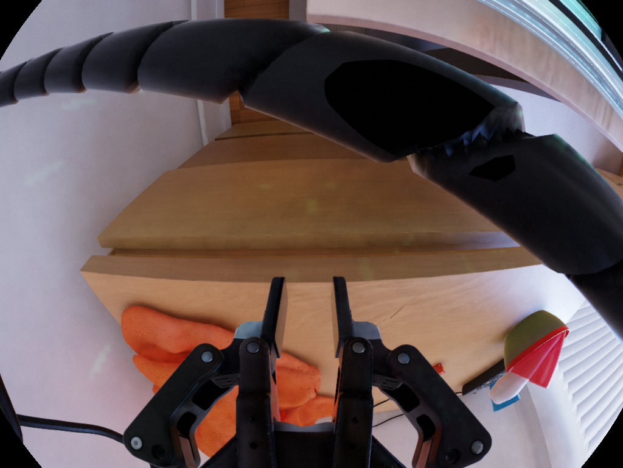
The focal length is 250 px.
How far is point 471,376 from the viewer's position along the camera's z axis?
374mm

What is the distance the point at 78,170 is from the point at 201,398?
0.36 m

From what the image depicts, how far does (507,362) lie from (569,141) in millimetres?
1448

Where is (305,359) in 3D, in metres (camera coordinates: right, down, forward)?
(-0.007, 0.149, 0.266)

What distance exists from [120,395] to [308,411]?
340mm

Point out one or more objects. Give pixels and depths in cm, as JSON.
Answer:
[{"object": "bowl", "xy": [515, 336], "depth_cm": 23.9}, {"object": "black remote control", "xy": [468, 390], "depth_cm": 37.0}, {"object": "dresser drawer", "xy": [338, 188], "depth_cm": 28.8}]

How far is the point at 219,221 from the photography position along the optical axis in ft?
0.77

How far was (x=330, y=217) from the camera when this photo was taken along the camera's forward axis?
23.7 cm

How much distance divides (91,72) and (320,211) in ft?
0.76

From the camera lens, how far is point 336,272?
0.631 feet

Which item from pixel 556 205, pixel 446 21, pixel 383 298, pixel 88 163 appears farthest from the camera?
pixel 88 163

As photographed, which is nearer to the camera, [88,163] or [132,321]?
[132,321]

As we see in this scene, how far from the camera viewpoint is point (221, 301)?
0.657ft

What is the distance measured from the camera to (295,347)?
0.808 ft

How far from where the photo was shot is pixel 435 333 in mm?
240

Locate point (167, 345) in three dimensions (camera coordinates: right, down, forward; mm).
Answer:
(-150, 116, 207)

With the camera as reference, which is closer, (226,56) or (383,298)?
(226,56)

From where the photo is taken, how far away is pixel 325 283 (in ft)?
0.61
